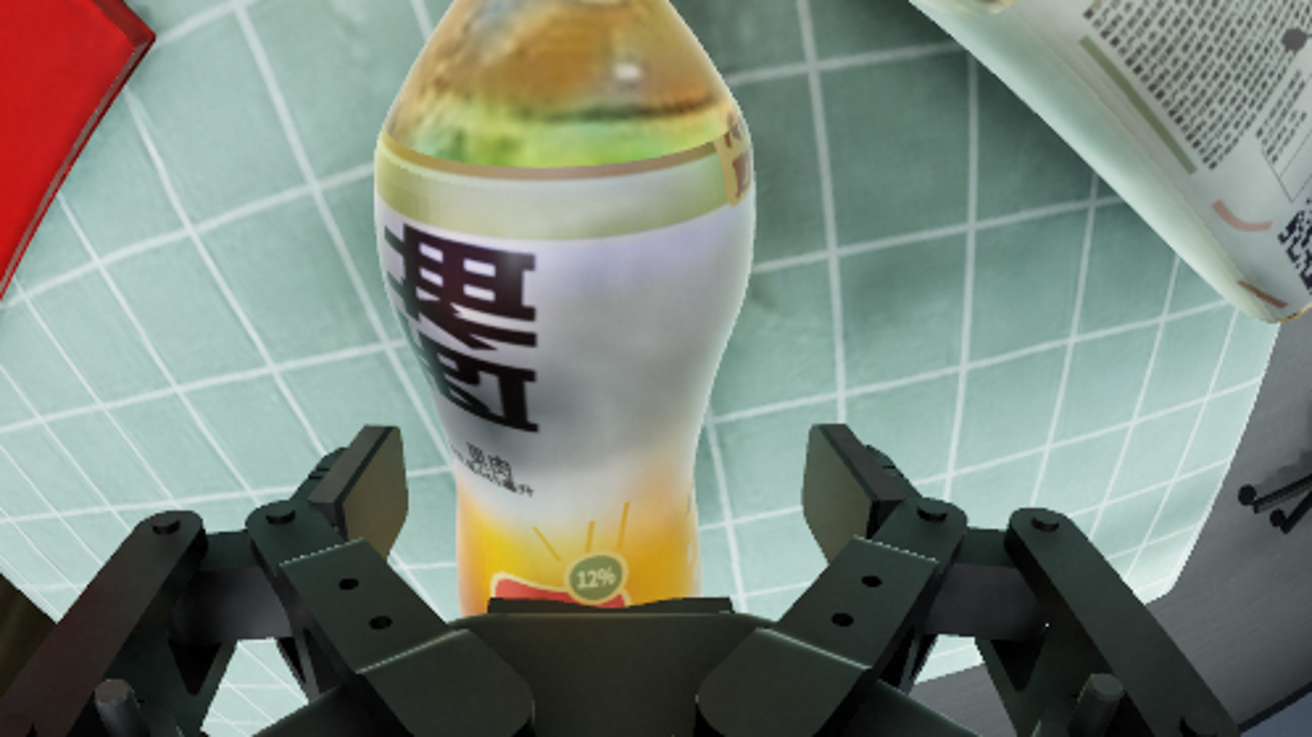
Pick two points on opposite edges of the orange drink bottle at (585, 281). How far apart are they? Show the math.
Actual span ≈ 5.9 cm
Edges: (387, 295), (750, 271)
Apparent span = √((750 - 387)² + (295 - 271)²) = 364 px
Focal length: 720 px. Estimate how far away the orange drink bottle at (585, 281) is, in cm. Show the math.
Depth = focal length × actual span / apparent span = 720 × 5.9 / 364 = 11.7 cm
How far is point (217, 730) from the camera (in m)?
0.362
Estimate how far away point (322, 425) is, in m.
0.202
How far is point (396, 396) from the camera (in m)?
0.194
